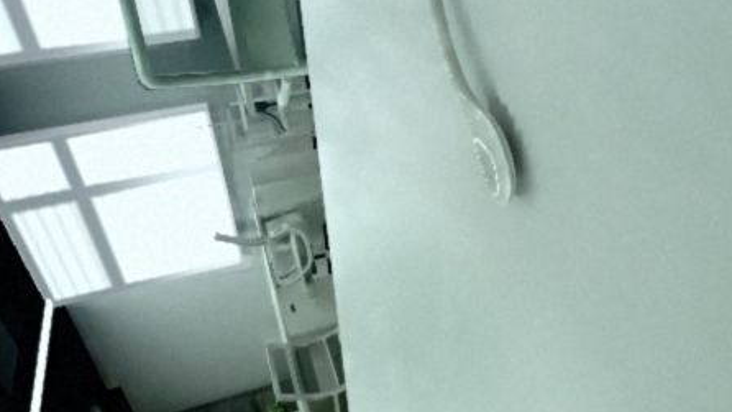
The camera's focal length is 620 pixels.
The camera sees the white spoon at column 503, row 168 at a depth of 8.5 inches.
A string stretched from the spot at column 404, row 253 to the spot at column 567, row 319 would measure 8.1 inches.
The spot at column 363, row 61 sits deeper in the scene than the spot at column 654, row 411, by 9.1 inches.
